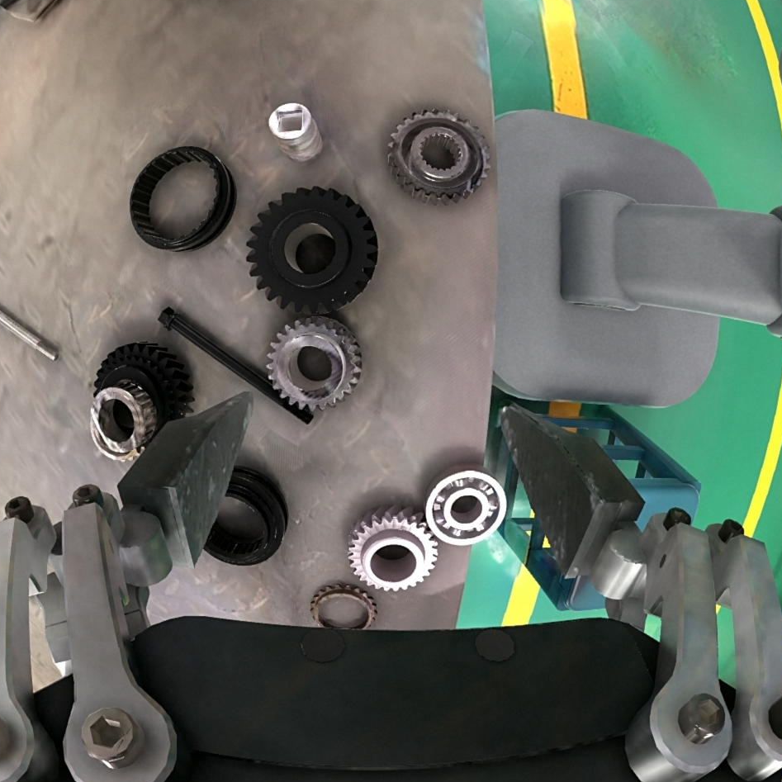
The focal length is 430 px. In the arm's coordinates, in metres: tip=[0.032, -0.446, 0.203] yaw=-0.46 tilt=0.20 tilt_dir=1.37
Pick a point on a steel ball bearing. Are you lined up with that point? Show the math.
Steel ball bearing: at (474, 477)
Spot straight below the gripper: (379, 355)
Gap right in the image ≈ 0.062 m
Gap up in the image ≈ -0.067 m
Image right, in the arm's axes = (cos(yaw), sin(yaw)) = (cos(-0.46), sin(-0.46)) = (0.896, -0.444)
Image up, in the arm's axes = (-sin(yaw), cos(yaw)) = (0.444, 0.896)
Move = gap right × image right + gap up × image up = 0.062 × (0.896, -0.444) + (-0.067) × (0.444, 0.896) = (0.026, -0.088) m
Goal = tip + move = (0.032, -0.446) + (0.026, -0.088) = (0.058, -0.534) m
Length of the move = √(0.026² + (-0.088)²) = 0.092 m
Lined up (within 0.02 m)? 0.092 ≥ 0.02, so no
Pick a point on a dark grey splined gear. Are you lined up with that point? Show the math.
Dark grey splined gear: at (422, 180)
Spot straight below the gripper: (379, 355)
Gap right in the image ≈ 0.020 m
Gap up in the image ≈ 0.104 m
Image right, in the arm's axes = (cos(yaw), sin(yaw)) = (cos(-0.46), sin(-0.46)) = (0.896, -0.444)
Image up, in the arm's axes = (-sin(yaw), cos(yaw)) = (0.444, 0.896)
Move = gap right × image right + gap up × image up = 0.020 × (0.896, -0.444) + 0.104 × (0.444, 0.896) = (0.064, 0.084) m
Goal = tip + move = (0.032, -0.446) + (0.064, 0.084) = (0.096, -0.362) m
Length of the move = √(0.064² + 0.084²) = 0.106 m
Lined up (within 0.02 m)? 0.106 ≥ 0.02, so no
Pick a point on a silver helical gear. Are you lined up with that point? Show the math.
Silver helical gear: at (334, 387)
Spot straight below the gripper: (379, 355)
Gap right in the image ≈ -0.023 m
Gap up in the image ≈ -0.015 m
Image right, in the arm's axes = (cos(yaw), sin(yaw)) = (cos(-0.46), sin(-0.46)) = (0.896, -0.444)
Image up, in the arm's axes = (-sin(yaw), cos(yaw)) = (0.444, 0.896)
Move = gap right × image right + gap up × image up = -0.023 × (0.896, -0.444) + (-0.015) × (0.444, 0.896) = (-0.027, -0.003) m
Goal = tip + move = (0.032, -0.446) + (-0.027, -0.003) = (0.005, -0.449) m
Length of the move = √((-0.027)² + (-0.003)²) = 0.027 m
Lined up (within 0.02 m)? 0.027 ≥ 0.02, so no
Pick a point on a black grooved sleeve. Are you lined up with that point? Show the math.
Black grooved sleeve: at (253, 484)
Spot straight below the gripper: (379, 355)
Gap right in the image ≈ -0.070 m
Gap up in the image ≈ -0.078 m
Image right, in the arm's axes = (cos(yaw), sin(yaw)) = (cos(-0.46), sin(-0.46)) = (0.896, -0.444)
Image up, in the arm's axes = (-sin(yaw), cos(yaw)) = (0.444, 0.896)
Move = gap right × image right + gap up × image up = -0.070 × (0.896, -0.444) + (-0.078) × (0.444, 0.896) = (-0.097, -0.039) m
Goal = tip + move = (0.032, -0.446) + (-0.097, -0.039) = (-0.065, -0.485) m
Length of the move = √((-0.097)² + (-0.039)²) = 0.105 m
Lined up (within 0.02 m)? 0.105 ≥ 0.02, so no
